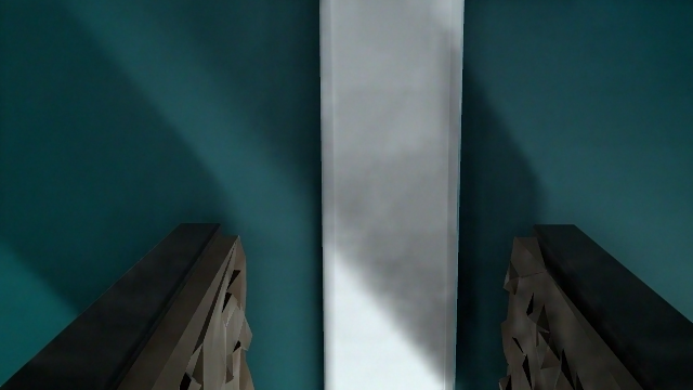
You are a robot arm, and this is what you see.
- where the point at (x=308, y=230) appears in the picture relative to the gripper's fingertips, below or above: above
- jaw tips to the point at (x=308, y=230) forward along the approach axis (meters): 0.006
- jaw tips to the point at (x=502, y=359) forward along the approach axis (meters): 0.006
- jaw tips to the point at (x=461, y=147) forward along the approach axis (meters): 0.006
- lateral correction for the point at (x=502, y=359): right
